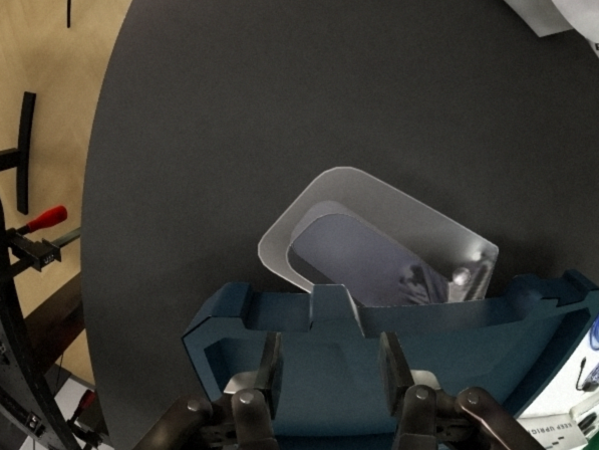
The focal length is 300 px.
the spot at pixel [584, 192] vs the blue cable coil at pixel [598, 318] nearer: spot at pixel [584, 192]
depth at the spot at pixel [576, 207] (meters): 0.217
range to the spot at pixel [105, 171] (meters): 0.230
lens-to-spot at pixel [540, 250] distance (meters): 0.236
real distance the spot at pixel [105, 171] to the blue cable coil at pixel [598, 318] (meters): 0.704
